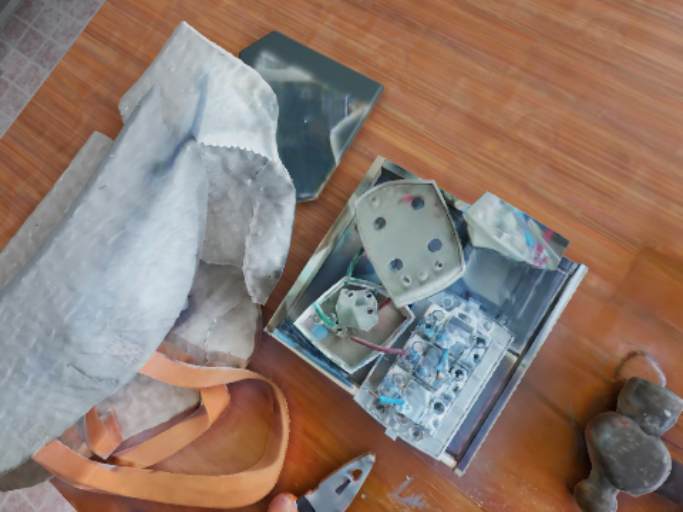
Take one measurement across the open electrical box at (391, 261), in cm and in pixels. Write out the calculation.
Real size ≈ 14.0 cm
Opposite edges: (325, 355), (440, 193)
Size in the image = √((440 − 325)² + (355 − 193)²) = 199 px
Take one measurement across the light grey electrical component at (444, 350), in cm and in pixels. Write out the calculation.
Real size ≈ 11.1 cm
Opposite edges: (390, 437), (476, 300)
Size in the image = √((476 − 390)² + (437 − 300)²) = 162 px
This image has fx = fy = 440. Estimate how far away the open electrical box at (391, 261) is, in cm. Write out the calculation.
Distance from the camera = focal length × real size ÷ size in the image = 440 × 14.0 ÷ 199 = 31.0 cm
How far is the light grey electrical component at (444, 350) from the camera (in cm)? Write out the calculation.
Distance from the camera = focal length × real size ÷ size in the image = 440 × 11.1 ÷ 162 = 30.1 cm
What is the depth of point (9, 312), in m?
0.37
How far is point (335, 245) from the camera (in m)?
0.35
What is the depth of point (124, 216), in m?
0.34
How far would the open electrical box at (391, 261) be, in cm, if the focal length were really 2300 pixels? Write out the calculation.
Distance from the camera = focal length × real size ÷ size in the image = 2300 × 14.0 ÷ 199 = 161.8 cm
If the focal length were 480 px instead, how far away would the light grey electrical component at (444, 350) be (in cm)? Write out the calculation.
Distance from the camera = focal length × real size ÷ size in the image = 480 × 11.1 ÷ 162 = 32.9 cm
